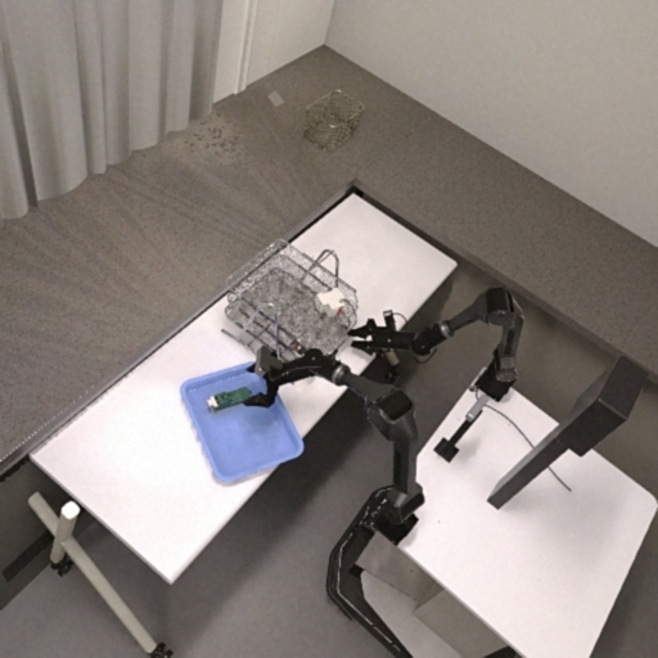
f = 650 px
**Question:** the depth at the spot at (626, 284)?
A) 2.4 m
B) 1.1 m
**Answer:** A)

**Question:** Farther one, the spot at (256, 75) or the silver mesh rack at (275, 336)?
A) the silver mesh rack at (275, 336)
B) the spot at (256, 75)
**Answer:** B)

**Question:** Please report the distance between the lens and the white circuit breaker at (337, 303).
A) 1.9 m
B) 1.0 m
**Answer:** A)

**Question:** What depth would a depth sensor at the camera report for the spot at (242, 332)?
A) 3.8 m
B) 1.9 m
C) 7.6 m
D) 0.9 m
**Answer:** B)

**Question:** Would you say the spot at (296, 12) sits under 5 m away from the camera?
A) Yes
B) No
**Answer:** A)

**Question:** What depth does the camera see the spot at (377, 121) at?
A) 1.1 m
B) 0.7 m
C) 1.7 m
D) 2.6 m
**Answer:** D)

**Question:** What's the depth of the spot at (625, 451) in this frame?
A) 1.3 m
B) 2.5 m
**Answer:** B)

